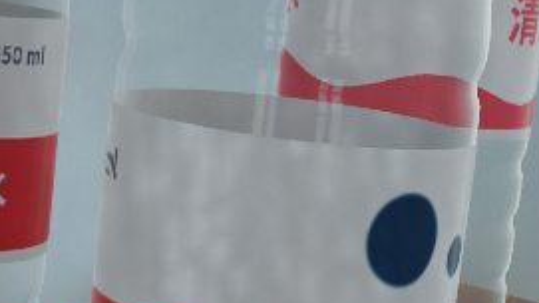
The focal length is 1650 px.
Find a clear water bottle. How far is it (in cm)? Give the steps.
Location: (259, 2)
Edge pixels: (101, 182), (467, 225)
Size in pixels = √((467 - 101)² + (225 - 182)²) = 369 px
True size ≈ 6.1 cm
Distance from the camera = focal length × true size / size in pixels = 1650 × 6.1 / 369 = 27.3 cm
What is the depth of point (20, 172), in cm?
44.2
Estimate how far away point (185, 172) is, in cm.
26.0
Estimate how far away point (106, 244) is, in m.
0.276
